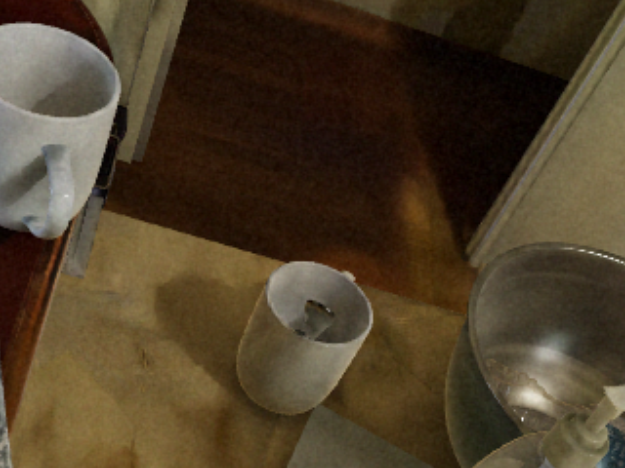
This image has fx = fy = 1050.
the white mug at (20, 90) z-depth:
64 cm
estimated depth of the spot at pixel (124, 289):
84 cm
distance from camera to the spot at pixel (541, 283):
87 cm
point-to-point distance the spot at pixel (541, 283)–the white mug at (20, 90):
45 cm
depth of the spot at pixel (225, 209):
238 cm
